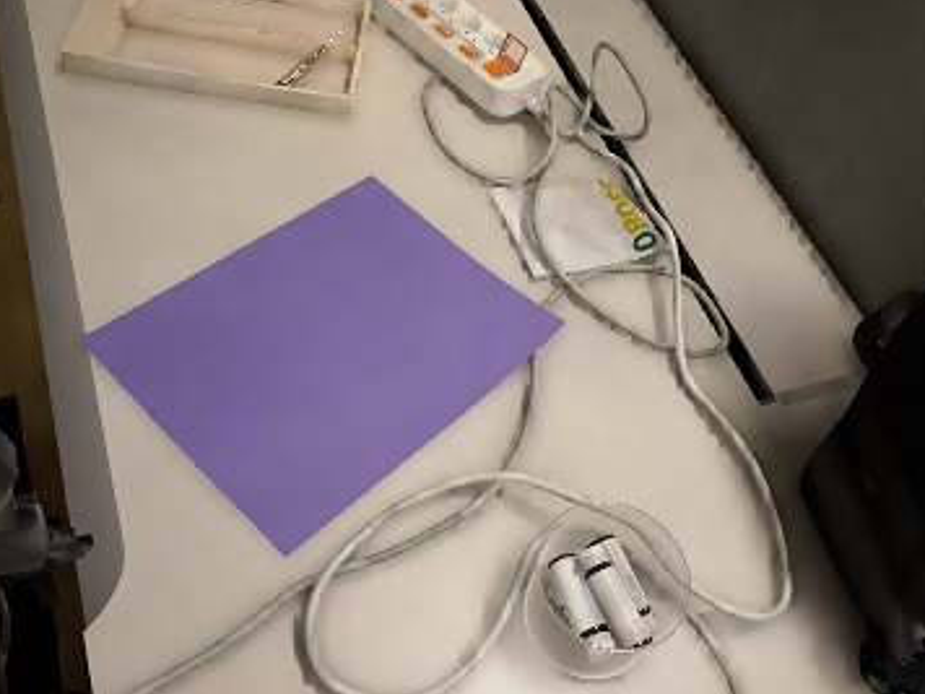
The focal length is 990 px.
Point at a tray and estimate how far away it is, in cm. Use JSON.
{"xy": [177, 37], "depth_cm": 104.9}
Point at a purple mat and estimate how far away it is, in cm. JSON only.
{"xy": [341, 347], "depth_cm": 85.5}
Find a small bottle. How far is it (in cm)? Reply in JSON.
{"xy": [596, 565], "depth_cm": 71.0}
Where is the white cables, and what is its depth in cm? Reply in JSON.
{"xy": [463, 669], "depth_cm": 68.2}
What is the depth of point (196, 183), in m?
0.937
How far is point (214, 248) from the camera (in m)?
0.895
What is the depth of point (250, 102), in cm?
101.6
